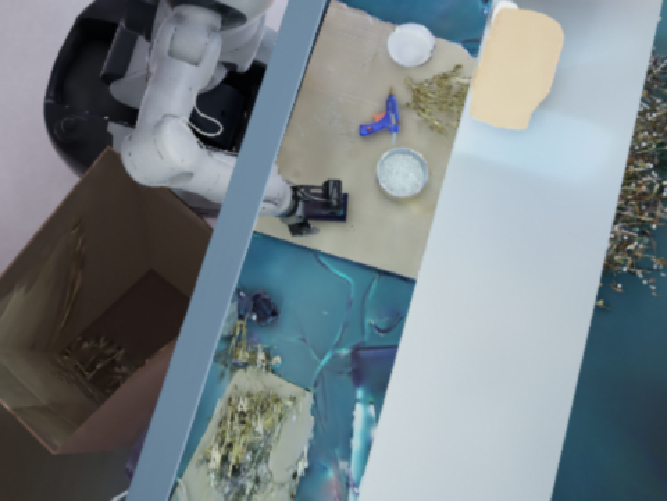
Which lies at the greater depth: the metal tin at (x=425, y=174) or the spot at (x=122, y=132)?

the spot at (x=122, y=132)

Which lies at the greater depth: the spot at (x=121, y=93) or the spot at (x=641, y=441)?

the spot at (x=121, y=93)

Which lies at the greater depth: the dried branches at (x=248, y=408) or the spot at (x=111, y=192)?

the spot at (x=111, y=192)

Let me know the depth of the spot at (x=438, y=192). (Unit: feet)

8.3 feet

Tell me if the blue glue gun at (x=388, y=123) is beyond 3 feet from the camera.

yep

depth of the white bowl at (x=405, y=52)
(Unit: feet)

8.5 feet

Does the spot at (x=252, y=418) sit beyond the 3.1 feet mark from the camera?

yep

